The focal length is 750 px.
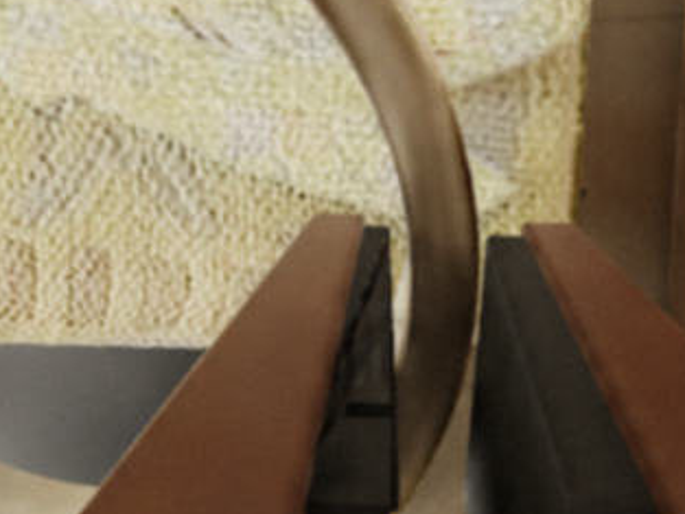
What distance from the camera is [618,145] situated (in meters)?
0.960

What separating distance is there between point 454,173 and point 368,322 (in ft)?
0.071

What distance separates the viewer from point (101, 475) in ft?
2.384

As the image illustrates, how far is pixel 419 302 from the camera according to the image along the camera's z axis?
0.208 feet

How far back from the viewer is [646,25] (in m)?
0.912

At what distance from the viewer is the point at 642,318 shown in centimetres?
4.2

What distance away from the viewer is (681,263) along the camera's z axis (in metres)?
0.895

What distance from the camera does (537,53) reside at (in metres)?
0.164

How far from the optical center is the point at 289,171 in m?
0.177

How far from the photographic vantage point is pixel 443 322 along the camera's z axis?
64 mm

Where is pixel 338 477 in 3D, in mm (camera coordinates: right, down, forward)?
(0, 9, 30)

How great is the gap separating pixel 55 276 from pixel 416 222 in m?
0.152

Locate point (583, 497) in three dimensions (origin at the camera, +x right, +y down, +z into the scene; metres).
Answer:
(0.009, 0.009, 0.027)

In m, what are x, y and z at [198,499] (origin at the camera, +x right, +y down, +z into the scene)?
(-0.005, 0.008, 0.026)

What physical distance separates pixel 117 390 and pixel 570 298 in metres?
0.698

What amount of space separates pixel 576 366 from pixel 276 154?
144 mm
